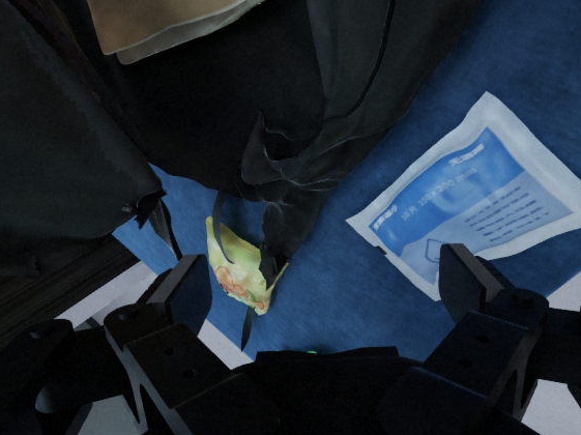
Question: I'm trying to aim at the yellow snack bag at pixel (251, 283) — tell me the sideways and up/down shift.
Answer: left 68 millimeters; down 117 millimeters

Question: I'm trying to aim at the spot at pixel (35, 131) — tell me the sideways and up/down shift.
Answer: left 122 millimeters; up 48 millimeters

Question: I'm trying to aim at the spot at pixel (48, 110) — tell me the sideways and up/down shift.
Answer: left 116 millimeters; up 56 millimeters

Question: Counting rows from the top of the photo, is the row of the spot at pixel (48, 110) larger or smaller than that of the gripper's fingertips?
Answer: smaller

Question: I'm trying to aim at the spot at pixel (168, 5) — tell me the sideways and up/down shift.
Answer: left 99 millimeters; up 116 millimeters

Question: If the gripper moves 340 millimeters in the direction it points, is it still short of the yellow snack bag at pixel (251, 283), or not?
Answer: no

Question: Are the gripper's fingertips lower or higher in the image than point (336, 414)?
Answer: higher

